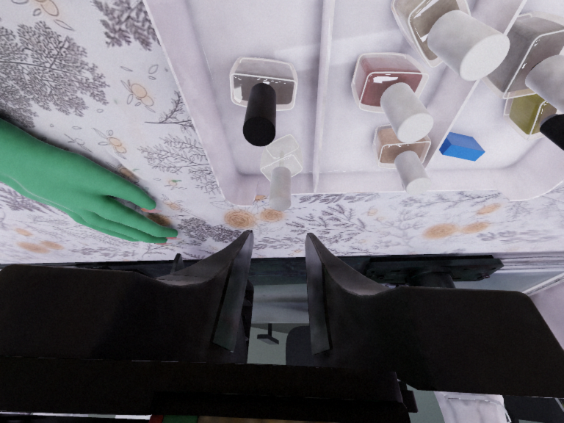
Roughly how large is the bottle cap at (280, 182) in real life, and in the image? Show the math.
Real size ≈ 3.3 cm
Opposite edges: (280, 166), (280, 210)
Size in the image = 210 - 166 = 44 px
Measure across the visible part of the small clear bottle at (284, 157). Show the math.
Real size ≈ 3.7 cm
Opposite edges: (260, 170), (301, 150)
Size in the image = √((301 - 260)² + (170 - 150)²) = 46 px
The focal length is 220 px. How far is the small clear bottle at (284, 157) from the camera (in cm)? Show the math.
Distance from the camera = focal length · real size / size in the image = 220 · 3.7 / 46 = 17.7 cm
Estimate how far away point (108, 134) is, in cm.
19.0
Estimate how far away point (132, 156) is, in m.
0.208
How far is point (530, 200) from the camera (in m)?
0.242
